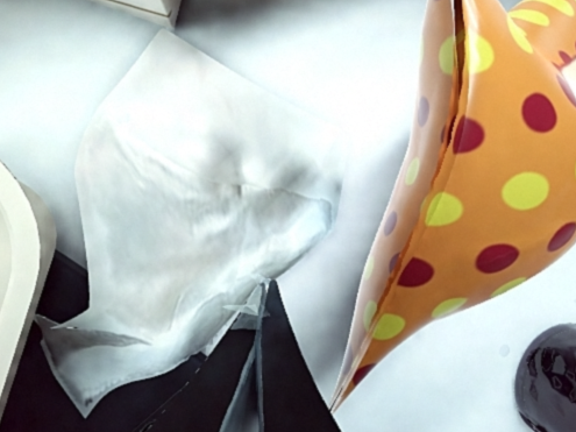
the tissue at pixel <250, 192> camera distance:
0.147 meters
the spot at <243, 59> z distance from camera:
0.154 meters
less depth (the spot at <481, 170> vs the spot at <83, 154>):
the spot at <481, 170>
